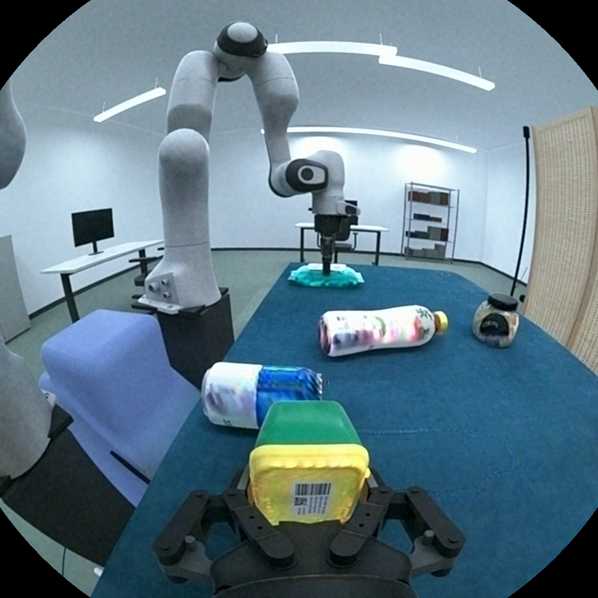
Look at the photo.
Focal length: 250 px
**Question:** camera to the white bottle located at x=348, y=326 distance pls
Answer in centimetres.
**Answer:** 34.2 cm.

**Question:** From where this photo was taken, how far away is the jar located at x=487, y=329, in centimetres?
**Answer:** 37.1 cm.

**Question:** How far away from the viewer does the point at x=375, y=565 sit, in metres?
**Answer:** 0.056 m.

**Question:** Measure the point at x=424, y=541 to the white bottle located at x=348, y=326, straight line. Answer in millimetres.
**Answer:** 286 mm.

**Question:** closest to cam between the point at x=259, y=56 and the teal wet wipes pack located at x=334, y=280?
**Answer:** The point at x=259, y=56.

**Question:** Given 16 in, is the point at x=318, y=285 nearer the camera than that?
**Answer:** Nope.

